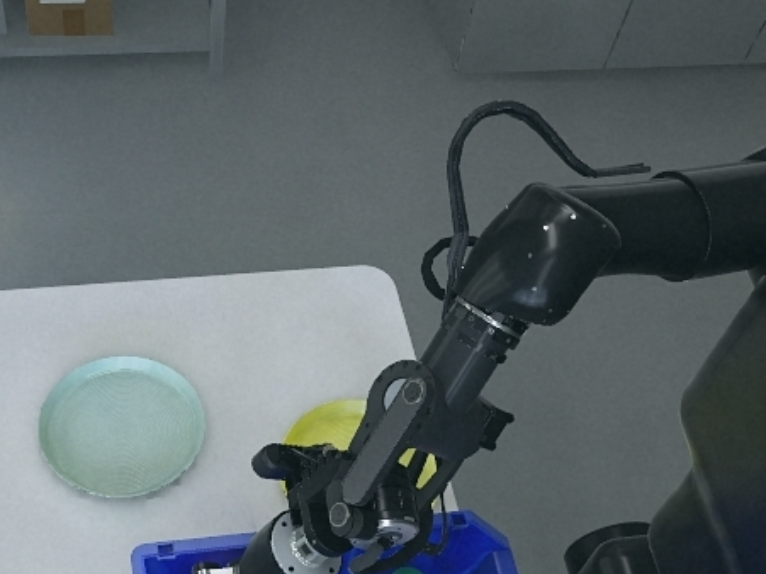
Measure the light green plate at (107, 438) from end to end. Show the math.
True span ≈ 19.0 cm
Edge pixels: (37, 426), (205, 426)
Apparent span = 205 − 37 = 168 px
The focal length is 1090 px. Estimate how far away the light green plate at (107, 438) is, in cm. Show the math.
Depth = focal length × true span ÷ apparent span = 1090 × 19.0 ÷ 168 = 123.3 cm
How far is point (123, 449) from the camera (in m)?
1.245
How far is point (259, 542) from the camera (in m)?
0.932
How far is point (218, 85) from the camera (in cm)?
266.9
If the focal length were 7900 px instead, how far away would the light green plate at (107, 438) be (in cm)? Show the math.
Depth = focal length × true span ÷ apparent span = 7900 × 19.0 ÷ 168 = 893.5 cm
